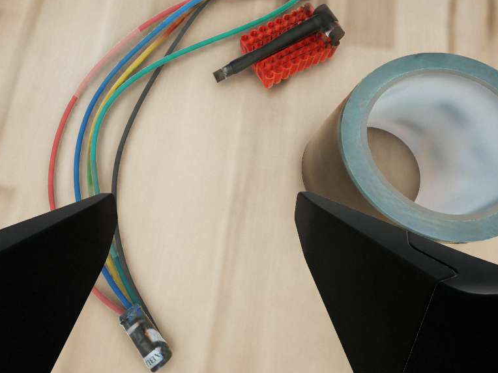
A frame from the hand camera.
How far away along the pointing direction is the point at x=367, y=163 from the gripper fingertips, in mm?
49mm from the fingertips.

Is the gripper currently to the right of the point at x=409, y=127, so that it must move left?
no

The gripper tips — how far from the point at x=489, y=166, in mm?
Around 171mm, I'd say.

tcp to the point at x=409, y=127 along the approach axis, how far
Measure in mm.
The point at x=409, y=127 is 119mm ahead.

